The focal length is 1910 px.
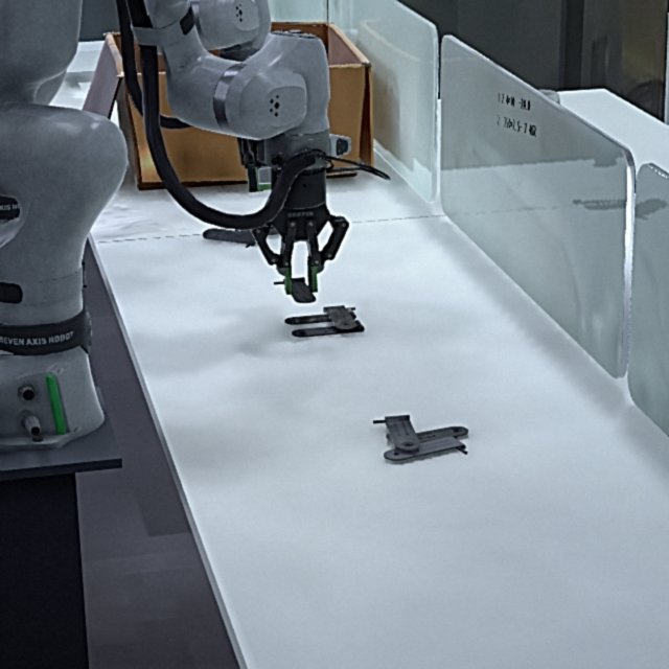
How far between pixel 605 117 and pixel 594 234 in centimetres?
148.2

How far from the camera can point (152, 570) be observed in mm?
3581

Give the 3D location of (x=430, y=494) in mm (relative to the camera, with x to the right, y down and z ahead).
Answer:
(106, 177, 2107)

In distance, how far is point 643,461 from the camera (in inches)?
85.96

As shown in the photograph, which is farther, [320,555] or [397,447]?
[397,447]

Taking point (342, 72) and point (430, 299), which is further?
point (342, 72)

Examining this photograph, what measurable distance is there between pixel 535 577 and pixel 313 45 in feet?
2.898

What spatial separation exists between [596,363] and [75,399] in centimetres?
69.5

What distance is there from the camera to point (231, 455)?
2227 millimetres

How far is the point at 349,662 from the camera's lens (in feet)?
5.754

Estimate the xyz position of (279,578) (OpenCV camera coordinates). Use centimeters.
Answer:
(-5.5, 24.5, 192.0)

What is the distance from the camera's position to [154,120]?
248.7 cm

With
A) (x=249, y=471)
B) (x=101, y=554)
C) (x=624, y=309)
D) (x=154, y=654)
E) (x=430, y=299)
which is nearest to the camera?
(x=249, y=471)

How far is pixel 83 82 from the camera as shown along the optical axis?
4317 millimetres

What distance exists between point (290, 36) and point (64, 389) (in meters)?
0.585

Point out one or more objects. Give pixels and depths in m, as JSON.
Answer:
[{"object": "frosted glass divider", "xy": [570, 262], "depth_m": 2.533}]

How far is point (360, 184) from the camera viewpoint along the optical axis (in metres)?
3.397

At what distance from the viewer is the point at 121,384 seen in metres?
4.531
